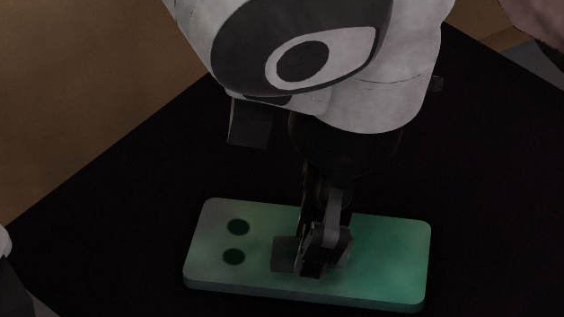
| point (280,211) distance from lens | 1.27 meters |
| point (376,255) to point (214,91) dist | 0.22 meters |
| camera depth of point (66,209) | 1.29 meters |
| point-to-point distance point (516,295)–point (280,211) | 0.19 meters |
